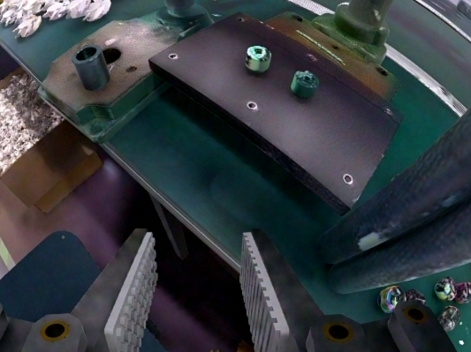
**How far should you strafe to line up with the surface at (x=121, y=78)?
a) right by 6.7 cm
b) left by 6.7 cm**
b

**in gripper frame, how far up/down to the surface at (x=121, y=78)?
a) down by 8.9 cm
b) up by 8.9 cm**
b

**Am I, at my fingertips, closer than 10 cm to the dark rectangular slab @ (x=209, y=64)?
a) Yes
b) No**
b

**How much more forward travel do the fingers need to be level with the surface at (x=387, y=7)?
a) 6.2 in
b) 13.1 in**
a

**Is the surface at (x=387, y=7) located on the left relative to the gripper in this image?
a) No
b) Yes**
a

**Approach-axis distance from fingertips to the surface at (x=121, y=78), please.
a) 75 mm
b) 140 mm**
b

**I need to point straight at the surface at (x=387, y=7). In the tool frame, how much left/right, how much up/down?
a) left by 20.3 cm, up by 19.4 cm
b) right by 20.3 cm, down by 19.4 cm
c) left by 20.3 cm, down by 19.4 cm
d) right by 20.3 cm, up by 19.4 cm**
d

